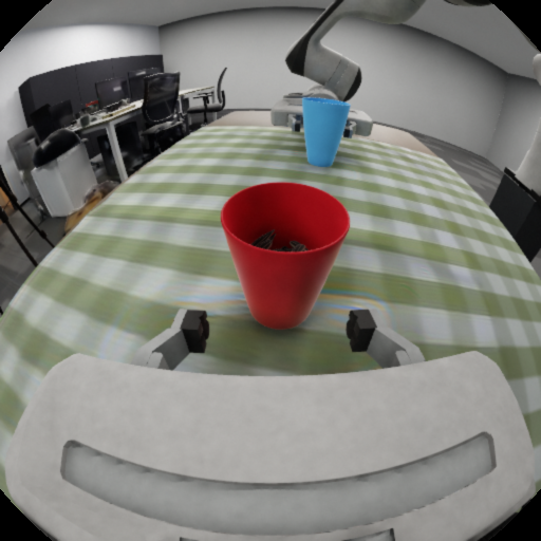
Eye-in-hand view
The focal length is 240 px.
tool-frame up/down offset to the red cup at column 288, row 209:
up by 4cm
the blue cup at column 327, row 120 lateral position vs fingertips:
right by 8cm
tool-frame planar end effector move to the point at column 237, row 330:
left by 3cm, then down by 3cm
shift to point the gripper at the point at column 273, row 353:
left by 0cm, then down by 4cm
